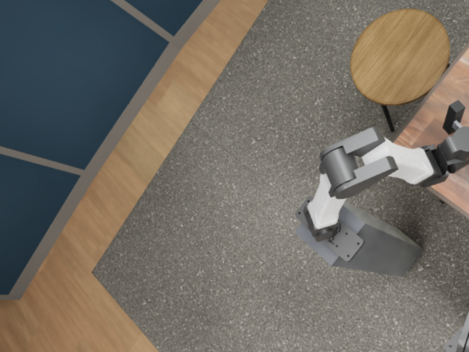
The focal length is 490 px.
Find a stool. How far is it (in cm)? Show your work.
Position in the image: (405, 73)
Edges: (365, 96), (435, 17)
Size in the image = √((435 - 365)² + (96 - 17)²) = 106 px
True size ≈ 33.9 cm
Depth = focal length × true size / size in the image = 490 × 33.9 / 106 = 156.7 cm
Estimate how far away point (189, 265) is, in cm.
245.6
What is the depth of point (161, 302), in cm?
249.7
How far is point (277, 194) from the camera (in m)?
2.303
